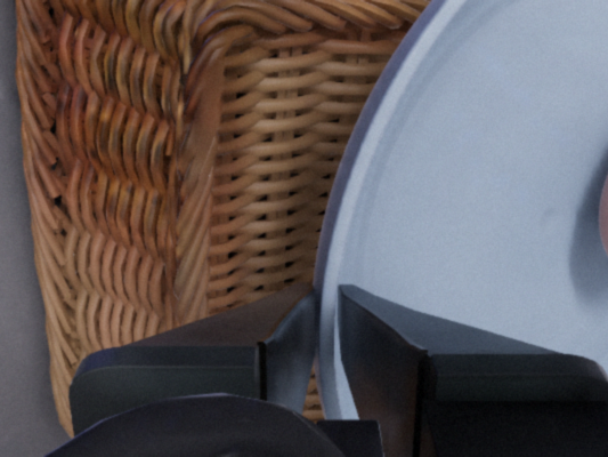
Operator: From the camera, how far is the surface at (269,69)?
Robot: About 21.7 cm
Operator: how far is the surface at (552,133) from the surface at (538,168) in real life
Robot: About 1.1 cm
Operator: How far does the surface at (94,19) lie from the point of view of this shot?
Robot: About 22.7 cm
